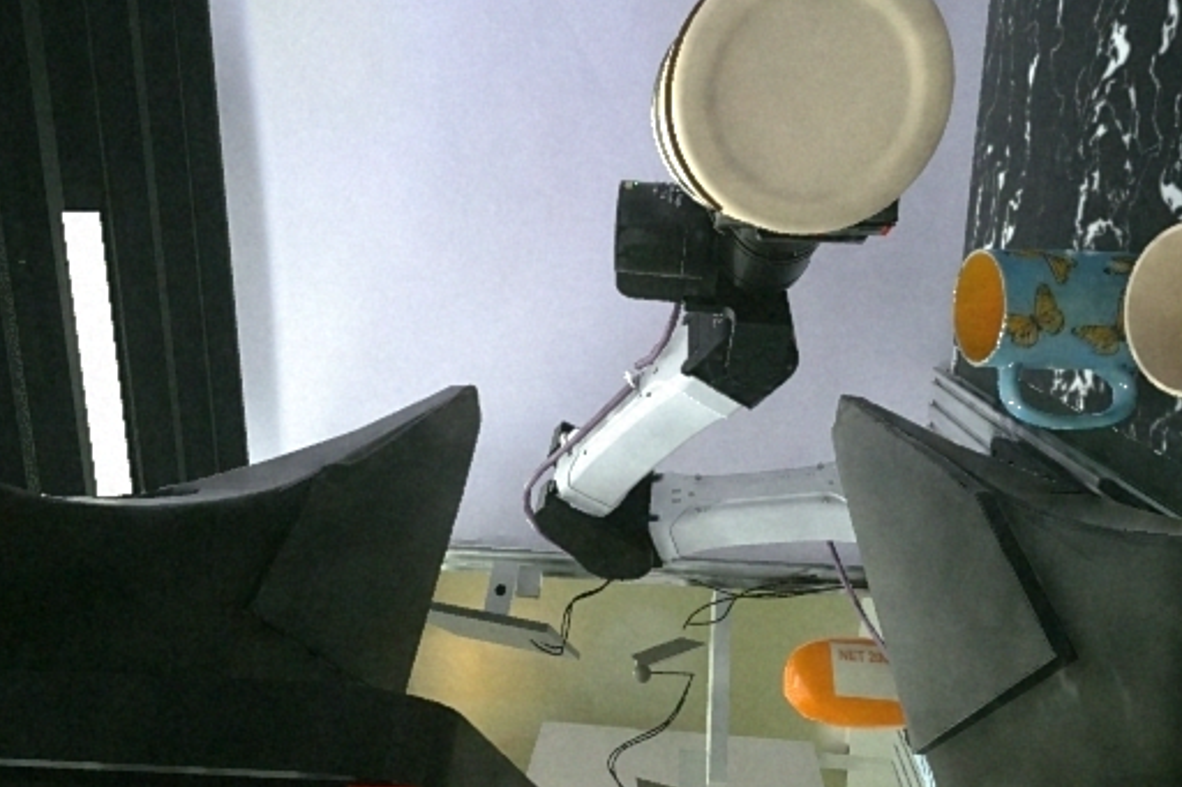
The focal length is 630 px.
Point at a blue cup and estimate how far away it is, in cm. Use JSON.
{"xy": [1016, 331], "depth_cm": 42.3}
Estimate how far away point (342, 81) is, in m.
0.83
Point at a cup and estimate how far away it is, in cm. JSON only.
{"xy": [836, 56], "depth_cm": 14.3}
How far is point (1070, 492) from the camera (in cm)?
8.3
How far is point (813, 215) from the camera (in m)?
0.15
